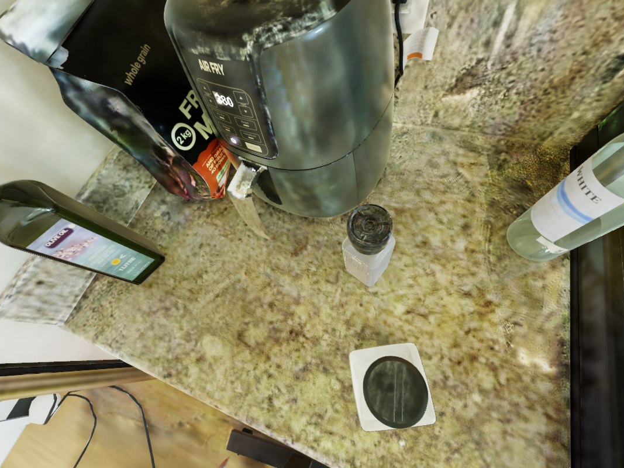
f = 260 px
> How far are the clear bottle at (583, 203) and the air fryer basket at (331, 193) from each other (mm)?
From the clear bottle at (583, 203) to the air fryer basket at (331, 193) it is 286 mm.
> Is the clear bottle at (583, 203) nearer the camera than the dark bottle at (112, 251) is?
Yes
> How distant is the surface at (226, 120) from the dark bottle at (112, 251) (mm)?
The Euclidean distance from the dark bottle at (112, 251) to the surface at (226, 120) measures 291 mm.
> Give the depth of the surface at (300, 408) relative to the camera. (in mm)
The surface at (300, 408) sits 375 mm from the camera.
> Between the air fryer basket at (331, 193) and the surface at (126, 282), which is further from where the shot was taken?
Ranking the surface at (126, 282) and the air fryer basket at (331, 193) by depth, the farther comes out as the surface at (126, 282).
